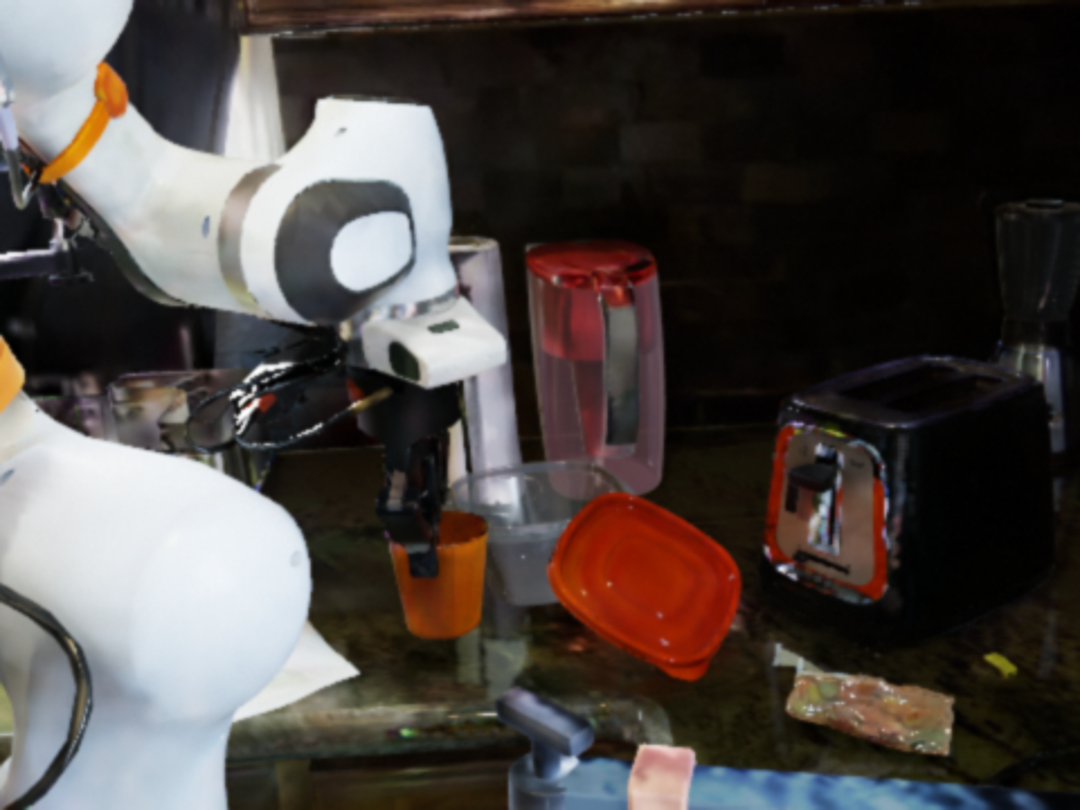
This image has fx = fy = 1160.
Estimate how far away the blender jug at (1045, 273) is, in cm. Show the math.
Real span ≈ 13.3 cm
Edge pixels: (1045, 200), (1045, 321)
Span in the image = 321 - 200 = 121 px
Distance from the camera = focal length × real span / span in the image = 1160 × 13.3 / 121 = 127.5 cm
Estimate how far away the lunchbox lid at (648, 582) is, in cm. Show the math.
Real span ≈ 15.7 cm
Edge pixels: (562, 533), (728, 628)
Span in the image = √((728 - 562)² + (628 - 533)²) = 191 px
Distance from the camera = focal length × real span / span in the image = 1160 × 15.7 / 191 = 95.4 cm
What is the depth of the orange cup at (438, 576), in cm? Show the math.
Real span ≈ 6.9 cm
Edge pixels: (398, 586), (485, 565)
Span in the image = √((485 - 398)² + (586 - 565)²) = 89 px
Distance from the camera = focal length × real span / span in the image = 1160 × 6.9 / 89 = 89.9 cm
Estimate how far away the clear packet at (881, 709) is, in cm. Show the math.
Real span ≈ 11.2 cm
Edge pixels: (794, 683), (951, 731)
Span in the image = √((951 - 794)² + (731 - 683)²) = 164 px
Distance from the camera = focal length × real span / span in the image = 1160 × 11.2 / 164 = 79.2 cm
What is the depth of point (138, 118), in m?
0.69
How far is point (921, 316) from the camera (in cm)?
147.6
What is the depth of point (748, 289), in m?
1.45
